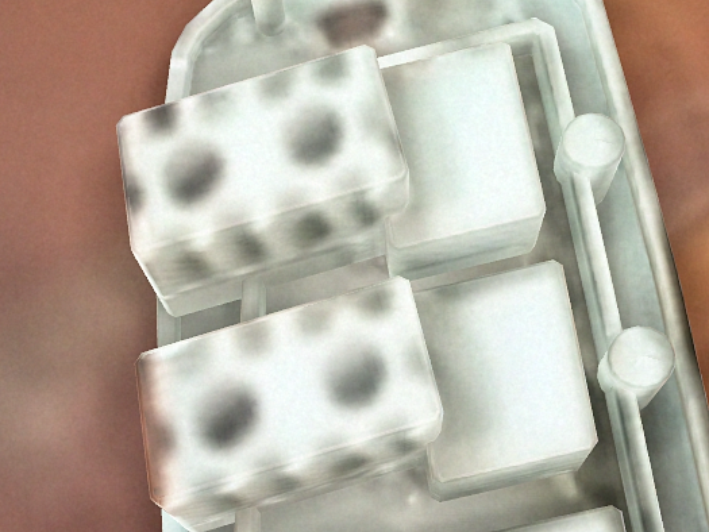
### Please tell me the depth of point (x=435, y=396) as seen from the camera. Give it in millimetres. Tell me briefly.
Approximately 94 mm.

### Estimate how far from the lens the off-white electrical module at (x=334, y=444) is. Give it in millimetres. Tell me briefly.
Roughly 93 mm.

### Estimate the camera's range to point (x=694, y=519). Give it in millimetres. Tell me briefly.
Around 110 mm.

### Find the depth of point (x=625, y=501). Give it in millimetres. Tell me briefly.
107 mm from the camera.

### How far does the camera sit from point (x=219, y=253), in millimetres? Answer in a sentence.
Point (x=219, y=253) sits about 104 mm away.

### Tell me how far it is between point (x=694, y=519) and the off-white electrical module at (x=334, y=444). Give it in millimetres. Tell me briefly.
Somewhere around 37 mm.

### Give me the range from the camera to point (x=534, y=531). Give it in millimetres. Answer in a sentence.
It's about 97 mm away.

